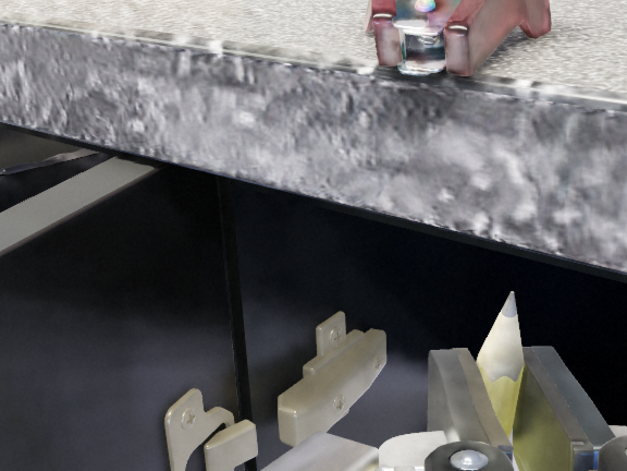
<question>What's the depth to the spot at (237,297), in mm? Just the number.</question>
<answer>315</answer>
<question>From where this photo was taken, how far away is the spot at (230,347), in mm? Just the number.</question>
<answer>317</answer>
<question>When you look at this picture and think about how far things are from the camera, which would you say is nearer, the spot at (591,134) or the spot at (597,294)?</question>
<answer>spot at (591,134)</answer>
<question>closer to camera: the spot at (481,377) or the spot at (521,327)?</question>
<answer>spot at (481,377)</answer>
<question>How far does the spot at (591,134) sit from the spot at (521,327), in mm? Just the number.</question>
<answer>342</answer>
